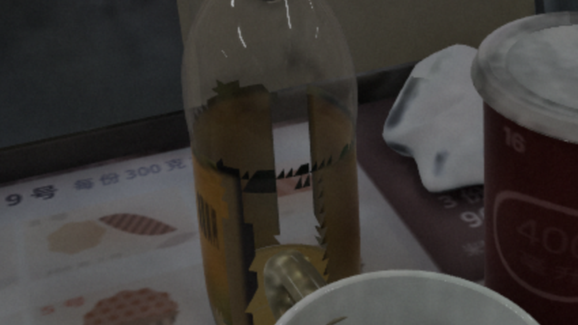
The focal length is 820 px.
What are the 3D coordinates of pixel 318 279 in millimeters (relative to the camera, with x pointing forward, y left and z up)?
(246, -9, -35)

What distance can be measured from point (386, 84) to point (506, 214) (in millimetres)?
230

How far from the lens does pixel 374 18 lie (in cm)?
70.0

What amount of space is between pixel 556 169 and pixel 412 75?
0.717ft

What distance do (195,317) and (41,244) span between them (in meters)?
0.098

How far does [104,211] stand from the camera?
0.429m

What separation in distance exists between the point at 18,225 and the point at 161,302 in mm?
102

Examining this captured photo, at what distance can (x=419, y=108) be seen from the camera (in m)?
0.456

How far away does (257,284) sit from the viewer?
29.3 centimetres

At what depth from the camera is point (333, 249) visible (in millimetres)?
293

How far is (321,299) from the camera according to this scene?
230 mm

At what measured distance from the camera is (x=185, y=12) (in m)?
0.598

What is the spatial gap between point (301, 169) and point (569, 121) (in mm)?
86

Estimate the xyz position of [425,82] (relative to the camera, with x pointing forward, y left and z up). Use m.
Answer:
(0.463, -0.078, 0.046)

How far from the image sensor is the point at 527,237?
11.33 inches

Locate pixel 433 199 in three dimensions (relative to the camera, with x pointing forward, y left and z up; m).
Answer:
(0.421, -0.075, -0.019)

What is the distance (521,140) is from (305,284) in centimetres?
8.7

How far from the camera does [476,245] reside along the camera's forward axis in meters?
0.389
